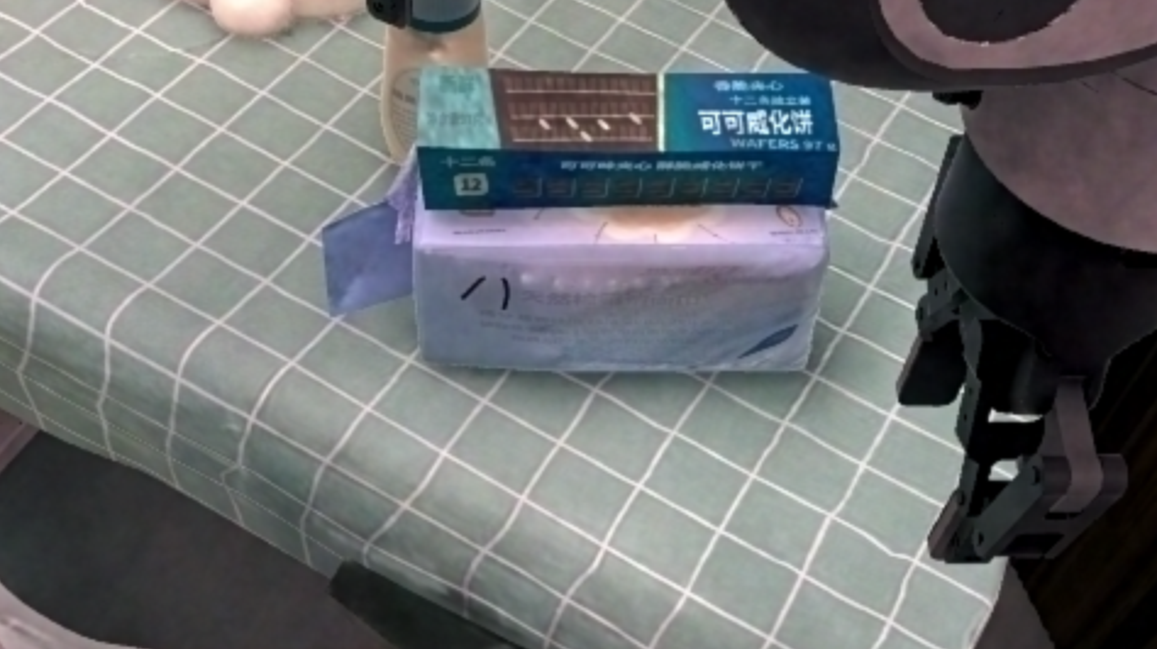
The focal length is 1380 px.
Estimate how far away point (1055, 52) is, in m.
0.250
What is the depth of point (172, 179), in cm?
79.8
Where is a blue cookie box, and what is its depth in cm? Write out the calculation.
Pixel: (789, 128)
Endpoints: (417, 137), (839, 137)
Size in pixels = 839 - 417 = 422 px
Real size ≈ 20.2 cm
Distance = focal length · real size / size in pixels = 1380 · 20.2 / 422 = 66.1 cm
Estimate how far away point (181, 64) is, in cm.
84.9
